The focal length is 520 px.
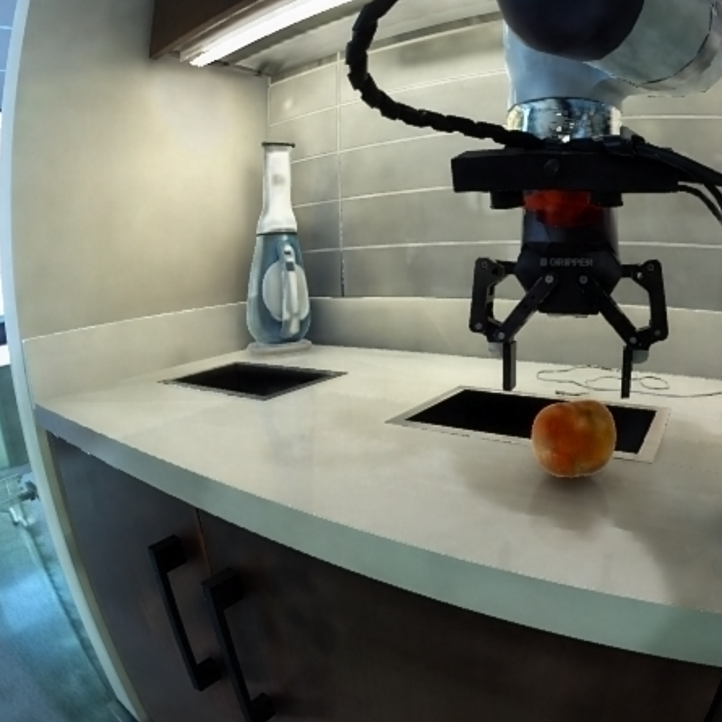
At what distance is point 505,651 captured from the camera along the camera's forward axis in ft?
0.993

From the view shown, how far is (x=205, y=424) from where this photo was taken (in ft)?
1.990

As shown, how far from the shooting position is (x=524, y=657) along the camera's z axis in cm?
29.4

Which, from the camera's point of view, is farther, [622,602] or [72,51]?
[72,51]

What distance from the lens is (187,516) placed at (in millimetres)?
512

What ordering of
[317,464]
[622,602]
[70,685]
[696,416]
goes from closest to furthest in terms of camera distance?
[622,602]
[317,464]
[696,416]
[70,685]

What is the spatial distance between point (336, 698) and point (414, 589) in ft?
0.703

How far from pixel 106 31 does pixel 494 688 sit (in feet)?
3.753

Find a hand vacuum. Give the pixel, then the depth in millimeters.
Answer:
(283, 283), 1007 millimeters

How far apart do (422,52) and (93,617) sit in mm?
1263

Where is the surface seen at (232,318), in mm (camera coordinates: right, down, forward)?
(-279, -92, 1108)

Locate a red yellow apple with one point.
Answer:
(588,443)

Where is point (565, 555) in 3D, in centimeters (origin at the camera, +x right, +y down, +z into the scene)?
(12.3, 11.9, 28.4)

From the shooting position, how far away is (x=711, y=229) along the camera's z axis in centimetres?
63.8

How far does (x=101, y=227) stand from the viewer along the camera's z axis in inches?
33.81

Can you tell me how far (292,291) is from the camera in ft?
3.304

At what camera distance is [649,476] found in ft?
1.233

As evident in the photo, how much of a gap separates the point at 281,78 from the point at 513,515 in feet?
3.667

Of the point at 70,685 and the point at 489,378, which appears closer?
the point at 489,378
